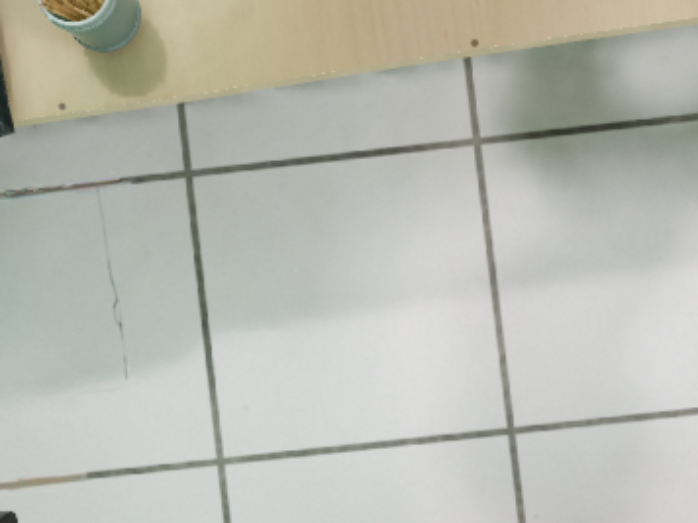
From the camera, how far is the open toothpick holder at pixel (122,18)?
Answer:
about 20.4 inches
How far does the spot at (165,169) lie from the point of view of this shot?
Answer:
about 32.8 inches
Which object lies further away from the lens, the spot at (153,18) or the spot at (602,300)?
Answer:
the spot at (602,300)
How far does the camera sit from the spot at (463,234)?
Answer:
about 32.3 inches
